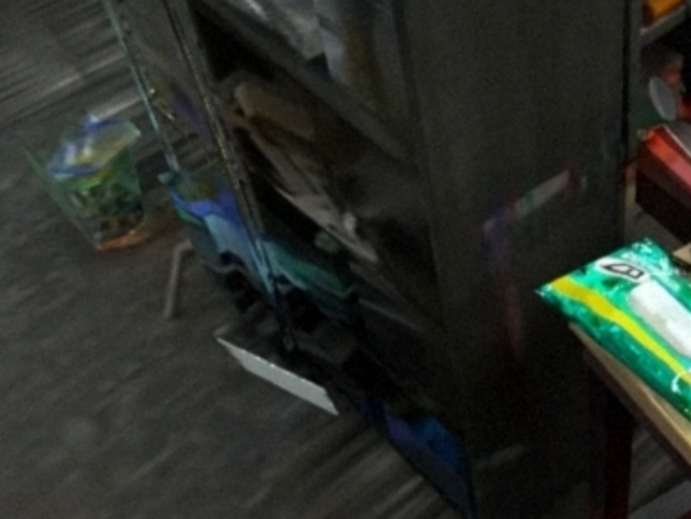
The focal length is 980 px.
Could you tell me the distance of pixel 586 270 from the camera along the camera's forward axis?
4.164ft

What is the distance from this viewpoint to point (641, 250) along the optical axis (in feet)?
4.17

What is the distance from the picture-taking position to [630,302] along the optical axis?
1.20 meters

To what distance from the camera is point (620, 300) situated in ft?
3.95

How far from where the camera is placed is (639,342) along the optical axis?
1.17 m

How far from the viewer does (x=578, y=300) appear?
4.006 feet

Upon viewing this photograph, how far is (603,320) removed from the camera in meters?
1.19
